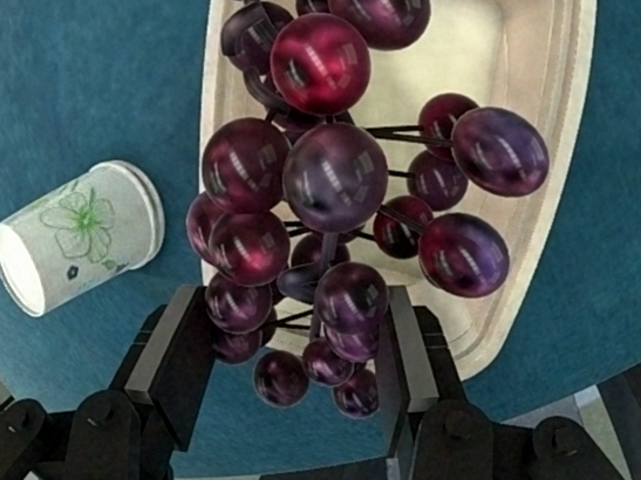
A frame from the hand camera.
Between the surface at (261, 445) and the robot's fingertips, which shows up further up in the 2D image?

the robot's fingertips

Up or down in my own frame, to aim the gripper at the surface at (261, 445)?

down

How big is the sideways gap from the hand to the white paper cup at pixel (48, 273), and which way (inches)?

left 4.7 inches

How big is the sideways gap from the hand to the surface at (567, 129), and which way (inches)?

right 3.2 inches

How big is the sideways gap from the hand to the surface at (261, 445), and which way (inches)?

left 1.9 inches

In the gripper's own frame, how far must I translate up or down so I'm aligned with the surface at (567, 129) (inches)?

up 2.0 inches

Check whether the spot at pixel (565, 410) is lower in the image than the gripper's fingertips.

yes

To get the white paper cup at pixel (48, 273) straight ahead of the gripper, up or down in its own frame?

down

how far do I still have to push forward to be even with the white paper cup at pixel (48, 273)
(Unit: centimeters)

4.2 centimeters

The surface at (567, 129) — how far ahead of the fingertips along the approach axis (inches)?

1.0 inches

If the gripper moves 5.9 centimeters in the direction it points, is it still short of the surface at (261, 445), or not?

yes

